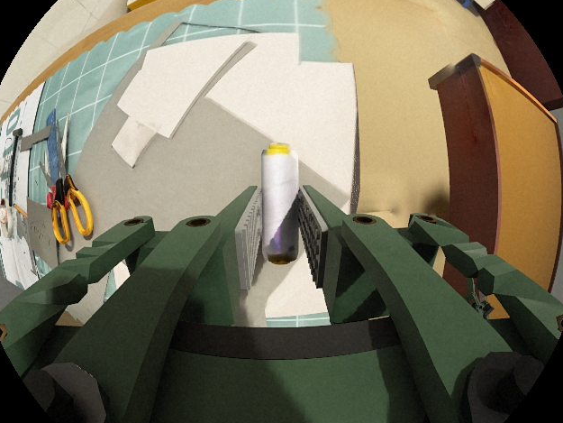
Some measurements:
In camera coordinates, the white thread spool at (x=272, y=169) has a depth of 11.2 cm.
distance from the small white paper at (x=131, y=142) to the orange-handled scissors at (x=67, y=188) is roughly 11.1 cm
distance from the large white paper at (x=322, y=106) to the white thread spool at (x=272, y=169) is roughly 10.0 cm
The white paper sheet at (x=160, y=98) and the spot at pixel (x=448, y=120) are 134.5 cm apart.
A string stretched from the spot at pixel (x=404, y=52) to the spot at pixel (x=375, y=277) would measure 157.6 cm.
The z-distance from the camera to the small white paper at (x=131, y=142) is 16.8 cm.
